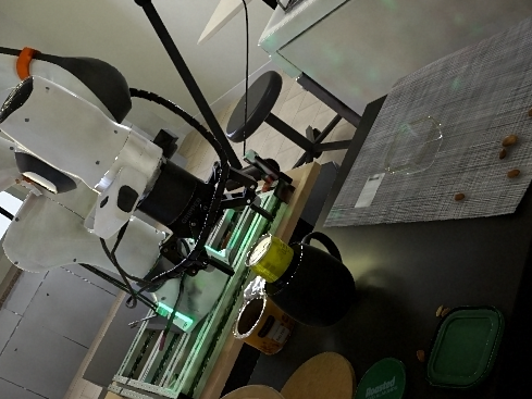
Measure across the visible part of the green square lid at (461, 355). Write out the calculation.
Real span ~ 9.7 cm
Opposite edges: (450, 389), (478, 305)
Span in the image = sqrt((478 - 450)**2 + (389 - 305)**2) = 89 px
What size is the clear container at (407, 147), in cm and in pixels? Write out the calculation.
Real span ~ 9.1 cm
Opposite edges: (403, 174), (427, 116)
Span in the image = sqrt((427 - 403)**2 + (174 - 116)**2) = 63 px
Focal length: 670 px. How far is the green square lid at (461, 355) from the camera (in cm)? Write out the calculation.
Distance from the camera = focal length * real span / span in the image = 670 * 9.7 / 89 = 73.0 cm
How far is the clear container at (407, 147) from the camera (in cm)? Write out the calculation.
Distance from the camera = focal length * real span / span in the image = 670 * 9.1 / 63 = 96.8 cm
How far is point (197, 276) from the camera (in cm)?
128.5
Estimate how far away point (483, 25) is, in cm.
115.2
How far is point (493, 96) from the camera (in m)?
0.93
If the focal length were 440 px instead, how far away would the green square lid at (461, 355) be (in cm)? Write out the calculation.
Distance from the camera = focal length * real span / span in the image = 440 * 9.7 / 89 = 48.0 cm
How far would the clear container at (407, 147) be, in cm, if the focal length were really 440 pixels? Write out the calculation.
Distance from the camera = focal length * real span / span in the image = 440 * 9.1 / 63 = 63.6 cm
